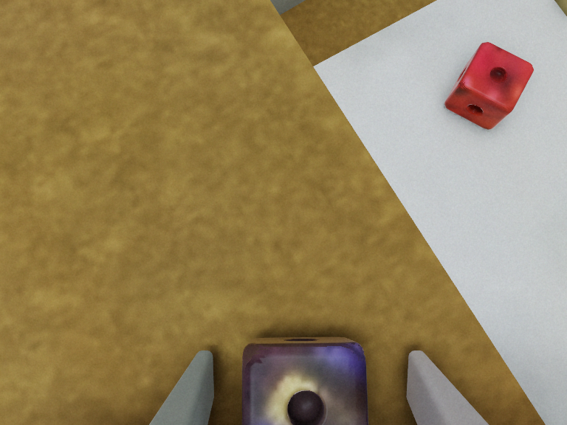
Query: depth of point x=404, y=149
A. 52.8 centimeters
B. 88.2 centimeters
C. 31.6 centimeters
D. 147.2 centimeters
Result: C
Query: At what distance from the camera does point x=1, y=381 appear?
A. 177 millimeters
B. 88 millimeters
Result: A
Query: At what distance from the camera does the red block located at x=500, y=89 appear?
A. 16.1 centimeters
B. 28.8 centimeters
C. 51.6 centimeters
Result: B
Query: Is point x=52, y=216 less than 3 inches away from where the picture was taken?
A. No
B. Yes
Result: A
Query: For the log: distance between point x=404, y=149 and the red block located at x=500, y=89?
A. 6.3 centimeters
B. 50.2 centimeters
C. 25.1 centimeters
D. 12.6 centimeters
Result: A
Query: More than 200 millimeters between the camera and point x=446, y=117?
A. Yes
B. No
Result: A
